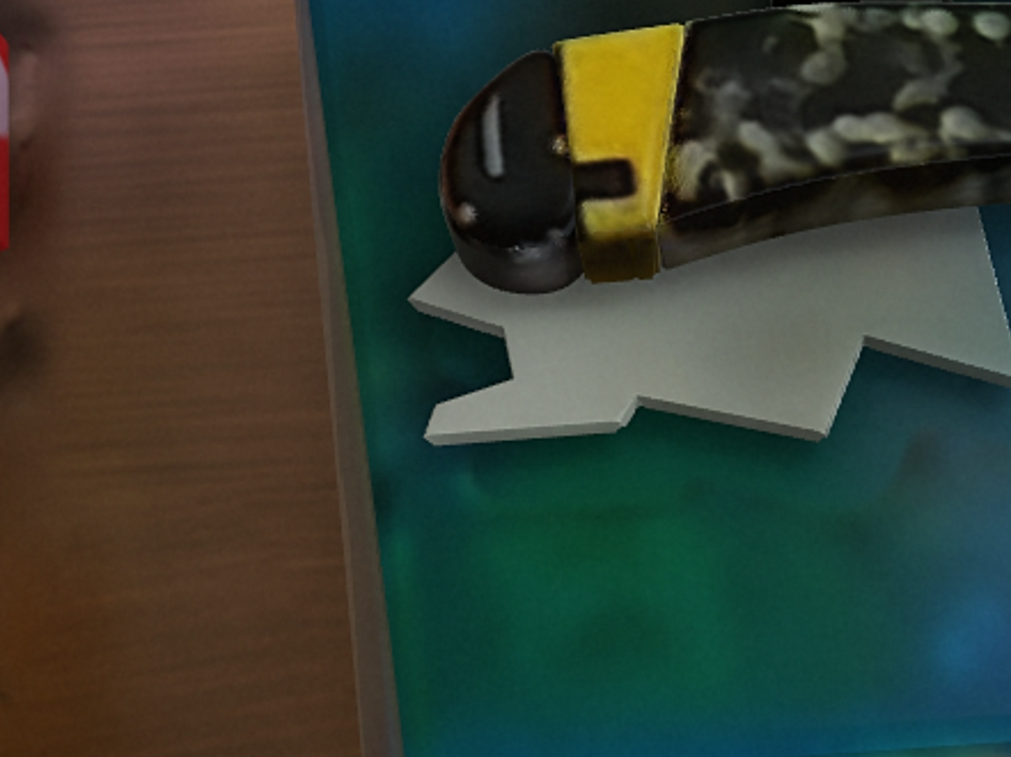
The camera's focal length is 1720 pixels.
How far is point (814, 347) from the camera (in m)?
0.283
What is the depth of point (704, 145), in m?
0.282
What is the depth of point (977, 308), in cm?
28.9
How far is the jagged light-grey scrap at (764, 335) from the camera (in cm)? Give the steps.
Real span ≈ 8.2 cm
Edge pixels: (508, 359), (1003, 314)
Span in the image = √((1003 − 508)² + (359 − 314)²) = 497 px
Depth = focal length × real span / span in the image = 1720 × 8.2 / 497 = 28.4 cm
